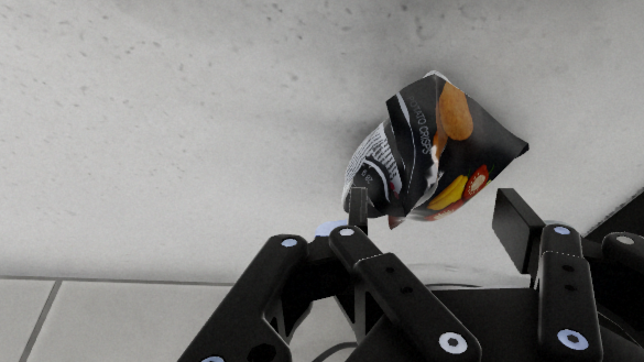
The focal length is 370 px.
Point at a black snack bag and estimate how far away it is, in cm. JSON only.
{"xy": [425, 150], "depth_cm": 19.3}
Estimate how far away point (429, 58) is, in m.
0.219
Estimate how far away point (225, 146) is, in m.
0.259
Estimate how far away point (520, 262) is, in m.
0.143
